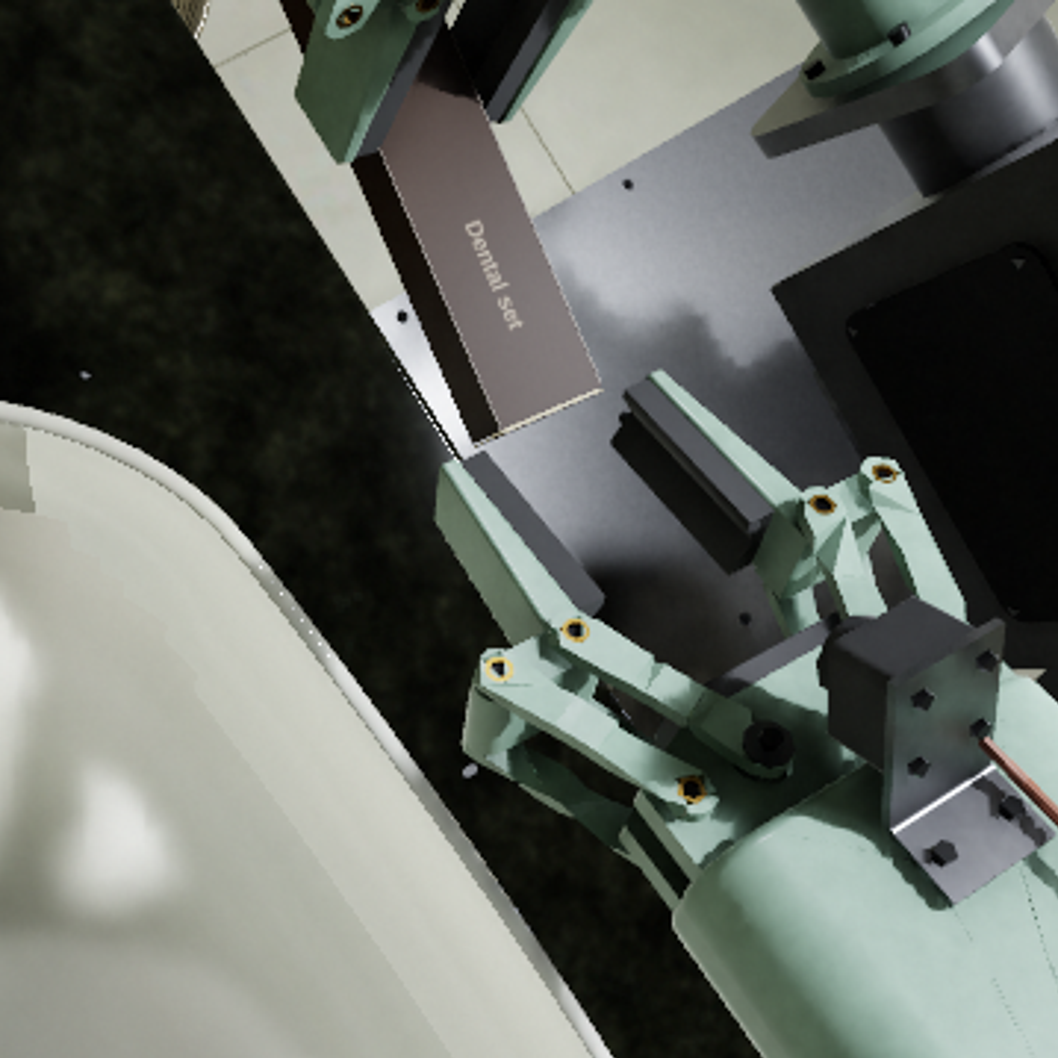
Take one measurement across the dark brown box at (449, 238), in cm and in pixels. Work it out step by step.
Physical span ≈ 3.6 cm
Opposite edges: (394, 262), (526, 206)
Span in pixels = √((526 - 394)² + (262 - 206)²) = 143 px
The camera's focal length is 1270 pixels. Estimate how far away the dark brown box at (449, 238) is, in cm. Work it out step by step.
Distance from the camera = focal length · physical span / span in pixels = 1270 · 3.6 / 143 = 32.0 cm
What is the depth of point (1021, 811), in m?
0.237
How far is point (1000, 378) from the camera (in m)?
0.640
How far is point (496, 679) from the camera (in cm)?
26.0
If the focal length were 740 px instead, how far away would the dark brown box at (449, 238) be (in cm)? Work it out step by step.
Distance from the camera = focal length · physical span / span in pixels = 740 · 3.6 / 143 = 18.6 cm
